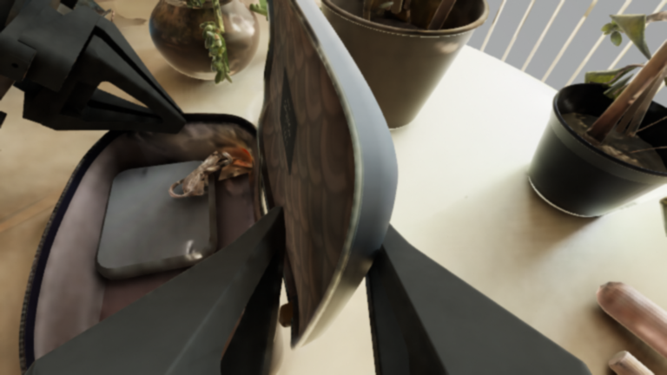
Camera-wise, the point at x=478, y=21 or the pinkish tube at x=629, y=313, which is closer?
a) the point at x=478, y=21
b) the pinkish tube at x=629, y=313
b
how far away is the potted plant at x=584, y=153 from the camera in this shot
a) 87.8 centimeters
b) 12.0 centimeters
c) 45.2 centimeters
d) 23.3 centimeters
d
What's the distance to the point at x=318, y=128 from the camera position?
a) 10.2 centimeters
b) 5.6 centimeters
a
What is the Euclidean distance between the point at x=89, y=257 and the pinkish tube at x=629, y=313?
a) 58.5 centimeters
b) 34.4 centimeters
b
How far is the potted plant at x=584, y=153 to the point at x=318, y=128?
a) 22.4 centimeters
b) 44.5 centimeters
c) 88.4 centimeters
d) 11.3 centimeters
a
